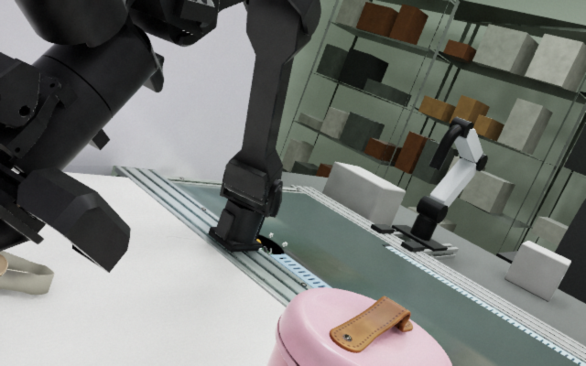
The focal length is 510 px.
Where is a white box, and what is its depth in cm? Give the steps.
Pixel: (540, 280)
Opposite edges: (526, 290), (548, 249)
Apparent size = sqrt((548 - 526)**2 + (290 - 249)**2) = 47 px
Physical size ~ 13.1 cm
Depth = focal length * physical size / apparent size = 510 * 13.1 / 47 = 142.1 cm
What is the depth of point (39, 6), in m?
0.27
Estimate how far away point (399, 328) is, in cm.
31.7
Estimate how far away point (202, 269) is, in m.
0.68
